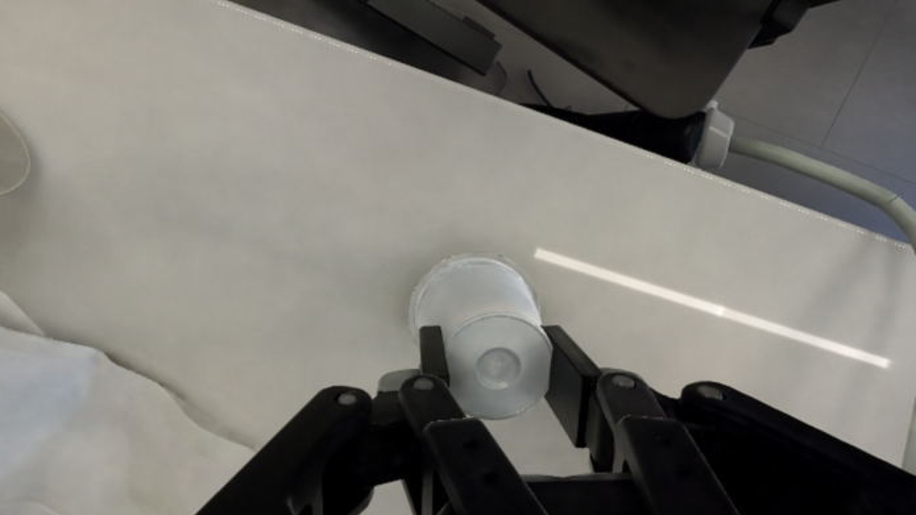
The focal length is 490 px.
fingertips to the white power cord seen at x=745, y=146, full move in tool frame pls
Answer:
right by 5.4 inches / up by 2.5 inches / forward by 3.3 inches
